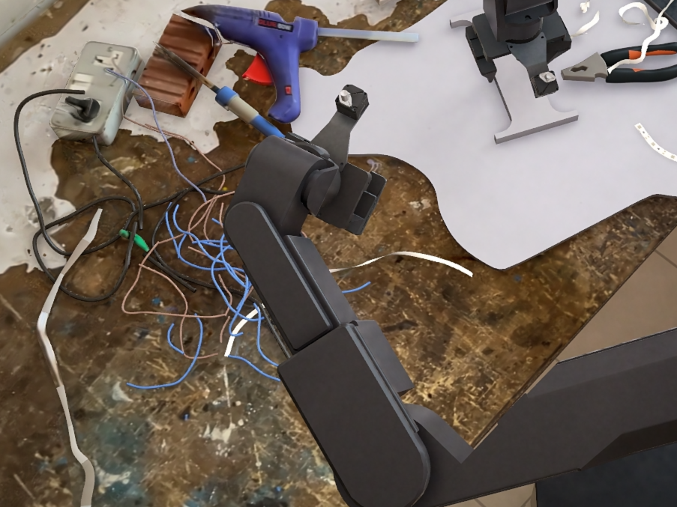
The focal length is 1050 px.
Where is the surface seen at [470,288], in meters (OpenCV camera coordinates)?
(0.162, 0.043, 1.288)

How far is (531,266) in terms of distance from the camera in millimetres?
1290

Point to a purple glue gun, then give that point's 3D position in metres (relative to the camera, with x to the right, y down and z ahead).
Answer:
(271, 33), at (-0.092, -0.301, 1.423)

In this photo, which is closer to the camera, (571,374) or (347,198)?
(571,374)

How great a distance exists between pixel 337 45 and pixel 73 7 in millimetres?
406

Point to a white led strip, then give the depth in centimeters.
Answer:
(675,157), 131.4 centimeters

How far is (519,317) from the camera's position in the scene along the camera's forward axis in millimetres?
1266

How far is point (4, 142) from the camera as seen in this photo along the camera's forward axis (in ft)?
4.791

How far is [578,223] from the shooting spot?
1297 mm

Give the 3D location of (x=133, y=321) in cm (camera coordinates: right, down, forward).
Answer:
(-26.0, 8.7, 132.7)

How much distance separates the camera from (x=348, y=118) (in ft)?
3.553

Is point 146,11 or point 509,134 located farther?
point 146,11

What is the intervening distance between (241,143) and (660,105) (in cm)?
55.2

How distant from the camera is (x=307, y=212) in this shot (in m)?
1.030

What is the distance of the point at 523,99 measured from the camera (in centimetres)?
136.0

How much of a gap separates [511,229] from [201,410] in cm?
44.3

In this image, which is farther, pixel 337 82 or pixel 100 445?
pixel 337 82

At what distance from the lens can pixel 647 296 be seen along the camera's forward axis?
2.274 meters

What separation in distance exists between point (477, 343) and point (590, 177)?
0.856 ft
